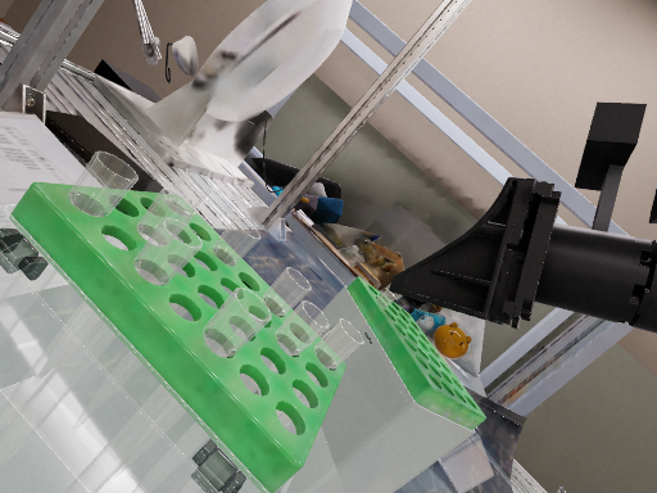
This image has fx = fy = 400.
dist the surface at column 510, row 68 to the surface at column 562, row 141 - 16.8 inches
farther from lens, the surface at column 510, row 68 or the surface at column 139, row 312 - the surface at column 510, row 68
the surface at column 562, row 141 camera depth - 72.2 inches
